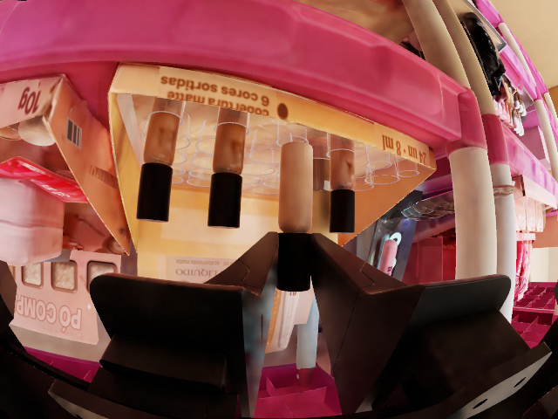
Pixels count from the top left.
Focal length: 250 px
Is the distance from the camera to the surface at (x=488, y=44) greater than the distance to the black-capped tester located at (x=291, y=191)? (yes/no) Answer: Yes.
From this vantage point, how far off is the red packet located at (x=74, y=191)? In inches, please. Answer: About 5.5 inches.
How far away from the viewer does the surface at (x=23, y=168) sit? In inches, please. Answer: About 3.5 inches.
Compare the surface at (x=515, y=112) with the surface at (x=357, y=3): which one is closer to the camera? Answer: The surface at (x=357, y=3).
